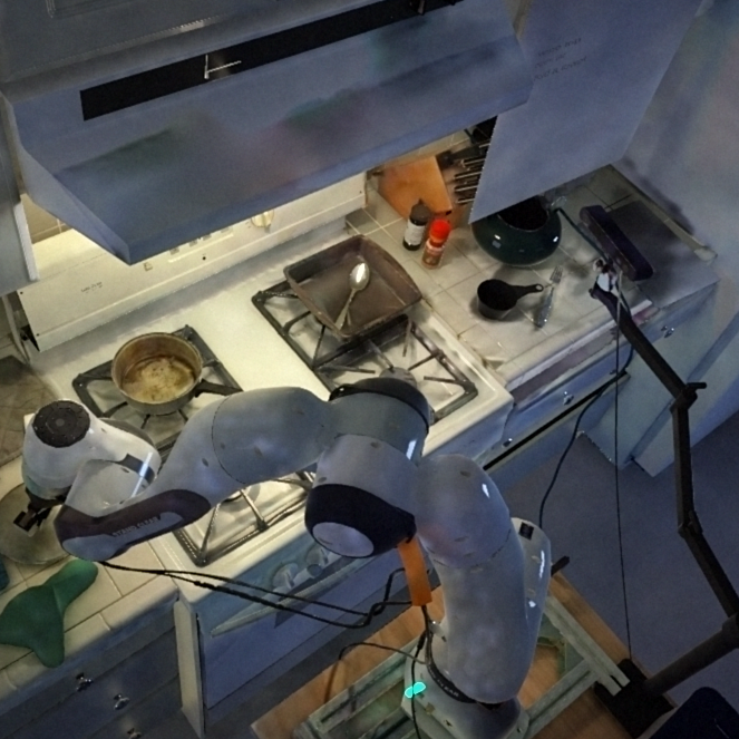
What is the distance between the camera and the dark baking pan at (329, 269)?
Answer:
1.83 meters
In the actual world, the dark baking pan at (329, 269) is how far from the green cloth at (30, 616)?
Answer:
0.92 meters
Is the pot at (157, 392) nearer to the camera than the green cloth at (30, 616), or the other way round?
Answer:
The green cloth
